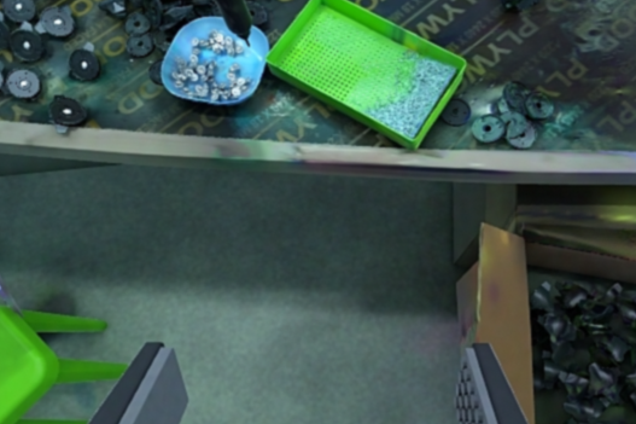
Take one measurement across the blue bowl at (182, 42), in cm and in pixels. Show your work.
Physical span ≈ 13.6 cm
Edge pixels: (169, 48), (261, 73)
Span in pixels = √((261 - 169)² + (73 - 48)²) = 95 px
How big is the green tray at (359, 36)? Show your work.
Physical span ≈ 25.6 cm
Edge pixels: (291, 24), (444, 108)
Span in pixels = √((444 - 291)² + (108 - 24)²) = 175 px
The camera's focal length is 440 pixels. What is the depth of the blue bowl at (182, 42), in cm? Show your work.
Depth = focal length × physical span / span in pixels = 440 × 13.6 / 95 = 63.0 cm
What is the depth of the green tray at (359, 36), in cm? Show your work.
Depth = focal length × physical span / span in pixels = 440 × 25.6 / 175 = 64.4 cm
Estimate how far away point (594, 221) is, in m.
0.69
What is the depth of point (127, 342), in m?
1.28
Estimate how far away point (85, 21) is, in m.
0.69
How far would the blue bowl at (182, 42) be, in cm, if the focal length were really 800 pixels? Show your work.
Depth = focal length × physical span / span in pixels = 800 × 13.6 / 95 = 114.5 cm
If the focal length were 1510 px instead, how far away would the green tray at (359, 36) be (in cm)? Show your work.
Depth = focal length × physical span / span in pixels = 1510 × 25.6 / 175 = 220.9 cm
